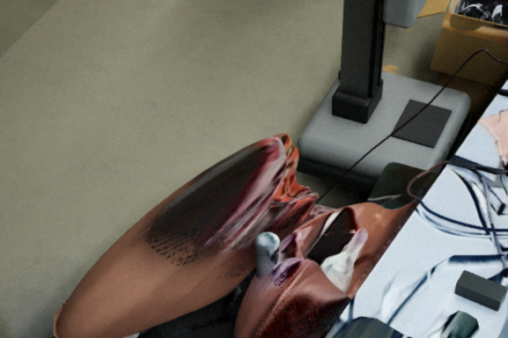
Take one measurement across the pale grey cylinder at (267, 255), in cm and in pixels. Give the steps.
True span ≈ 5.4 cm
Opposite edges: (256, 255), (278, 255)
Apparent span = 278 - 256 = 22 px
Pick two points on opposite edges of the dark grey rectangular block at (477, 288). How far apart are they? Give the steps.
True span ≈ 10.1 cm
Opposite edges: (457, 280), (504, 300)
Apparent span = √((504 - 457)² + (300 - 280)²) = 51 px
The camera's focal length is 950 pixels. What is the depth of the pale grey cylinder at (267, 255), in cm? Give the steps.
Distance = focal length · true span / apparent span = 950 · 5.4 / 22 = 233.2 cm
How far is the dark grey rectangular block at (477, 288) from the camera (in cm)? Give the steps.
Distance = focal length · true span / apparent span = 950 · 10.1 / 51 = 188.1 cm
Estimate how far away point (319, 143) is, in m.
3.15
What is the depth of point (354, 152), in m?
3.11
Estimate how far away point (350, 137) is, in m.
3.15
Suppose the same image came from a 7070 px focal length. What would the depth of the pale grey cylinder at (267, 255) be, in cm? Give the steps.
Distance = focal length · true span / apparent span = 7070 · 5.4 / 22 = 1735.4 cm
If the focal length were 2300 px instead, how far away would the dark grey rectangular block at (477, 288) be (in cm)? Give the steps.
Distance = focal length · true span / apparent span = 2300 · 10.1 / 51 = 455.5 cm
